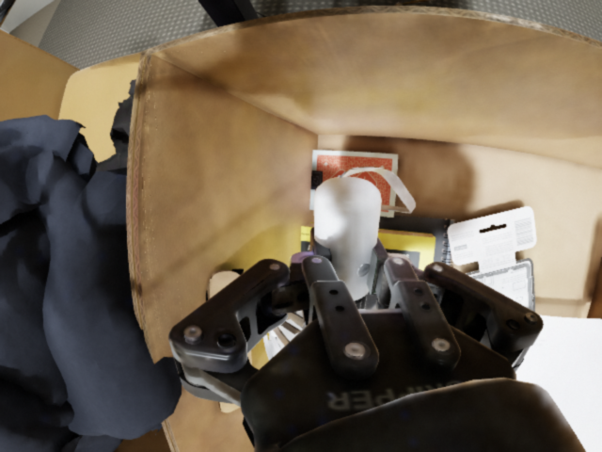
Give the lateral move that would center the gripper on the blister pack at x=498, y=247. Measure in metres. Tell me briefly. 0.182 meters to the right.
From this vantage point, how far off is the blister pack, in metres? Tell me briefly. Roughly 0.262 meters.
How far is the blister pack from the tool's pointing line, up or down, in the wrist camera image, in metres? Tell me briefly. Estimate: 0.045 meters down.
